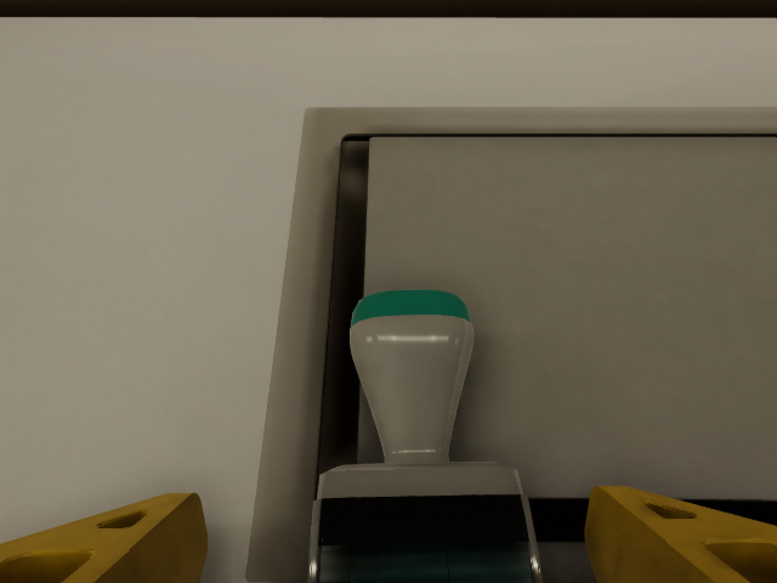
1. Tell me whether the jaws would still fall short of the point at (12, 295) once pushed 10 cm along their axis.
no
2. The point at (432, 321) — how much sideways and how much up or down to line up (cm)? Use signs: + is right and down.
(0.8, -2.8)
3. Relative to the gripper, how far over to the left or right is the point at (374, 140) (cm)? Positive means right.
-0.5
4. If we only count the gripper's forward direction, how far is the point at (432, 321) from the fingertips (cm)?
2.2
